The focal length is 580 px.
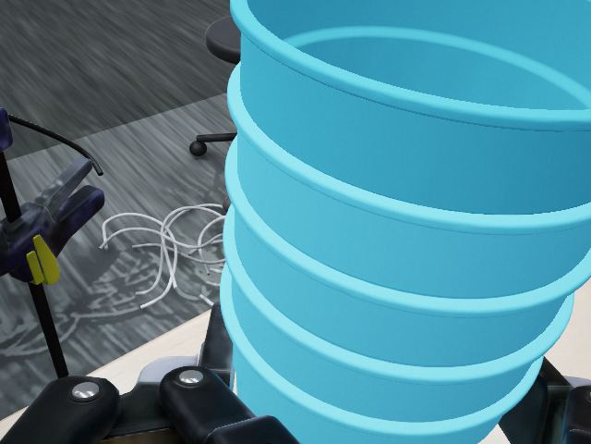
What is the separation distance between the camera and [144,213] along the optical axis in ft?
6.298

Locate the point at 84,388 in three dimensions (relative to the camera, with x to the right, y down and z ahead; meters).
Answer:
(-0.038, 0.030, 0.103)

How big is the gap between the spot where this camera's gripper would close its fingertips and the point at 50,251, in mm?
406

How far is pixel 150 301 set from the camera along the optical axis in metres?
1.628

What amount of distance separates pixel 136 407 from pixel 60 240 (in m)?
0.439

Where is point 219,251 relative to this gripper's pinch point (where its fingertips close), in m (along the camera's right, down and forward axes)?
(-0.253, 0.059, 1.630)

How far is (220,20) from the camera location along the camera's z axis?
6.197ft

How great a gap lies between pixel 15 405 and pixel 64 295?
349 millimetres

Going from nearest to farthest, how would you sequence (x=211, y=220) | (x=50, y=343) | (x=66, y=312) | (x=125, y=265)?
(x=50, y=343) → (x=66, y=312) → (x=125, y=265) → (x=211, y=220)

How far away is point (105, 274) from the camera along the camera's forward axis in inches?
66.89

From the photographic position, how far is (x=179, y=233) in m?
1.850

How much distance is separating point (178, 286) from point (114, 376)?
4.726ft

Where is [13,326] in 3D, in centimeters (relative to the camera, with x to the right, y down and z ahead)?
(-74.8, 27.8, 153.7)

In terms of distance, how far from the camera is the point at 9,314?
61.79 inches

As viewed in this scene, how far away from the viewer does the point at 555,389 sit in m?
0.124

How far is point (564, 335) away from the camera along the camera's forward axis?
29.9cm

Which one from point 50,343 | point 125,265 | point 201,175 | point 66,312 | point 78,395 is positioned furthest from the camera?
point 201,175

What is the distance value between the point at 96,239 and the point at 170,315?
0.411m

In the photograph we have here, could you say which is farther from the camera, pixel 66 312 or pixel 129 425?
pixel 66 312

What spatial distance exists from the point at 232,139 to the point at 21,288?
0.863 metres

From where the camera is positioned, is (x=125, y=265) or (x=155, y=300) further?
(x=125, y=265)

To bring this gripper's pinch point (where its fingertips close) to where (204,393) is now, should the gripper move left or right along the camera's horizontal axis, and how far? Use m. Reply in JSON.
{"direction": "left", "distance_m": 0.034}

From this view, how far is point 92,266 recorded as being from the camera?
1720 millimetres

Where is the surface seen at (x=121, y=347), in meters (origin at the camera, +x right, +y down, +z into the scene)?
(-0.451, 0.324, 1.503)

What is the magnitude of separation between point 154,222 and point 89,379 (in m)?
1.828

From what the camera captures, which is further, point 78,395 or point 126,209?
point 126,209

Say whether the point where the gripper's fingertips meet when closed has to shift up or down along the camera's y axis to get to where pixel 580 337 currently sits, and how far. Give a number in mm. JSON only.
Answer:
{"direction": "down", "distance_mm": 28}
